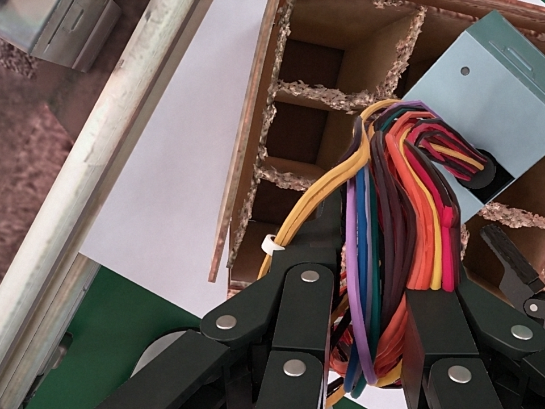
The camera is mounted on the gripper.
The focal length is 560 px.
the power supply at pixel (465, 102) distance to camera (cm):
24.8
closer: the spot at (296, 382) or the spot at (410, 10):
spot at (296, 382)
the spot at (473, 104) z distance from camera (cm):
24.6
the spot at (472, 165) observed depth (cm):
24.6
